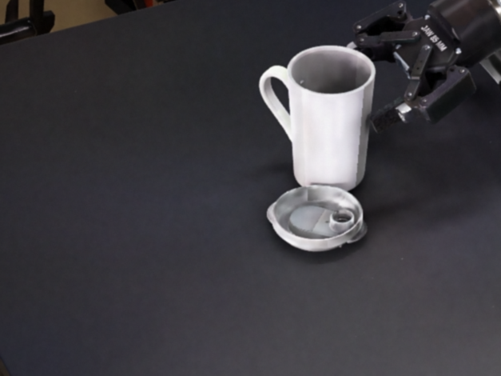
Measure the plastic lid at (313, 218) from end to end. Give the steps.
Physical span ≈ 8.9 cm
Edges: (274, 229), (361, 206)
Span in the image = √((361 - 274)² + (229 - 206)²) = 90 px
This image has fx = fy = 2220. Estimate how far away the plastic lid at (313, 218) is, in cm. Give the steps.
Distance from the camera = focal length × physical span / span in the image = 2220 × 8.9 / 90 = 219.5 cm
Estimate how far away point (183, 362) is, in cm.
199.9
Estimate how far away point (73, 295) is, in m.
2.070
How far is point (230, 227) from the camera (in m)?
2.150
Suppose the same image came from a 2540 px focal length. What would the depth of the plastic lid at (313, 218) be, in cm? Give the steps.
Distance from the camera = focal length × physical span / span in the image = 2540 × 8.9 / 90 = 251.2 cm
